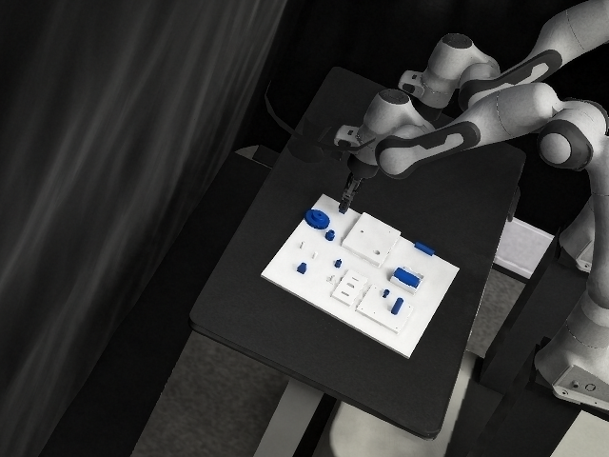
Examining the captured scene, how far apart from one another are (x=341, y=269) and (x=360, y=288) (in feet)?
0.23

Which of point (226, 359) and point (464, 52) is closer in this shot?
point (464, 52)

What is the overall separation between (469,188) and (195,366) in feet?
3.13

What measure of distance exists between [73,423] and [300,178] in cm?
90.2

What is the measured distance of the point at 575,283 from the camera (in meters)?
3.73

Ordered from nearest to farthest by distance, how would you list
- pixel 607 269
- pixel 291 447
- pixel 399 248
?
pixel 607 269, pixel 291 447, pixel 399 248

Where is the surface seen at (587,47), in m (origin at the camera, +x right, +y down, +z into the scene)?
(0.657, -0.421, 3.339)

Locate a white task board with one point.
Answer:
(369, 276)

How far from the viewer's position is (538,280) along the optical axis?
378.0 cm

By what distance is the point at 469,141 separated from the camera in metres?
3.13

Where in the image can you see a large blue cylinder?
[406,277]

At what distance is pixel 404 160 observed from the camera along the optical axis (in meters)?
3.20

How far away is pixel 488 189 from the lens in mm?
3823

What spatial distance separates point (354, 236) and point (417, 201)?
295 millimetres

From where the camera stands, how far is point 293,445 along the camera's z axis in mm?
3270

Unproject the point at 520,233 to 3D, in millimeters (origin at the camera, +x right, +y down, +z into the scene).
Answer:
(729, 18, 4840)

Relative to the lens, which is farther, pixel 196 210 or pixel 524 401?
pixel 196 210

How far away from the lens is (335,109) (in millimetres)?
3869

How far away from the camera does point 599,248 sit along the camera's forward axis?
10.124 ft
